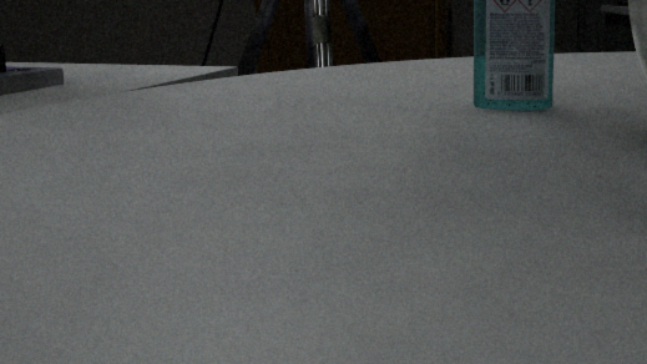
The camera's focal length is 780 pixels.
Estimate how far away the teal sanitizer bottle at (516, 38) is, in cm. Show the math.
Actual size ≈ 4.9 cm
Opposite edges: (474, 38), (554, 38)
Size in pixels = 554 − 474 = 80 px
Distance from the camera = focal length × actual size ÷ size in pixels = 780 × 4.9 ÷ 80 = 47.8 cm
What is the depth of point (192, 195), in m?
0.288
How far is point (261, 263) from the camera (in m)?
0.216
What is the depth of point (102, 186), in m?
0.301
